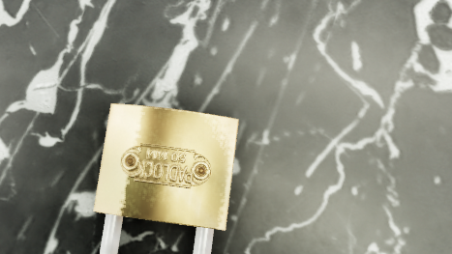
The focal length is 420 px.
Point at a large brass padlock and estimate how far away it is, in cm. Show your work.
Location: (148, 164)
Edge pixels: (93, 206), (226, 222)
Span in pixels = √((226 - 93)² + (222 - 206)²) = 134 px
Physical span ≈ 4.6 cm
Distance from the camera = focal length · physical span / span in pixels = 420 · 4.6 / 134 = 14.4 cm
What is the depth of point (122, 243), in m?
0.156
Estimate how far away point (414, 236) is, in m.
0.150
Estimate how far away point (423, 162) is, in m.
0.154
